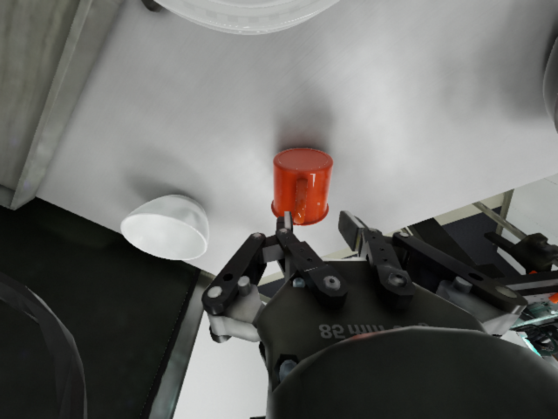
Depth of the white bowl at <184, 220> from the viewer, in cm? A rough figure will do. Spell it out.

Twenty-five centimetres

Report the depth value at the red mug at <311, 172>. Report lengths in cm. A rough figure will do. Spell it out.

Nineteen centimetres

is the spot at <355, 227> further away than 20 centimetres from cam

No

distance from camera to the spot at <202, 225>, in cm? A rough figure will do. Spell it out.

Twenty-eight centimetres

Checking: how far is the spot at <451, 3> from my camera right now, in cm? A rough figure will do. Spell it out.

Sixteen centimetres

